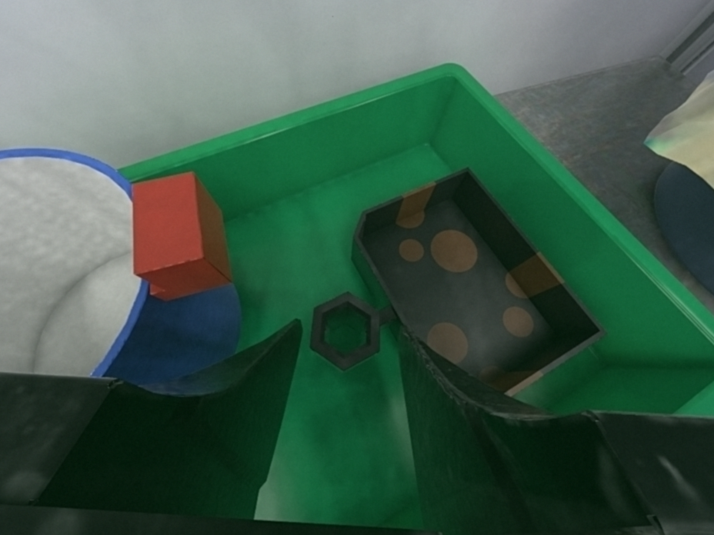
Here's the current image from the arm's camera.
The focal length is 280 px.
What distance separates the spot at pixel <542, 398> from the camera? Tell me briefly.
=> About 17.3 centimeters from the camera.
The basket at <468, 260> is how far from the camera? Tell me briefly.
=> 20.1 centimeters or so.
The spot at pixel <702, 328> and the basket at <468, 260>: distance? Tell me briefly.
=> 11.1 centimeters or so.
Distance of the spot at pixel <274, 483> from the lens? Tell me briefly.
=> About 15.0 centimeters.
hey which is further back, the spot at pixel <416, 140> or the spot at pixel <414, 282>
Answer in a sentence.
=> It would be the spot at pixel <416, 140>.
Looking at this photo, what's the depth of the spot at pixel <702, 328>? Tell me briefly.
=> Roughly 13.3 centimeters from the viewpoint.
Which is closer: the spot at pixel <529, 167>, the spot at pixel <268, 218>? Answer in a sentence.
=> The spot at pixel <529, 167> is nearer.
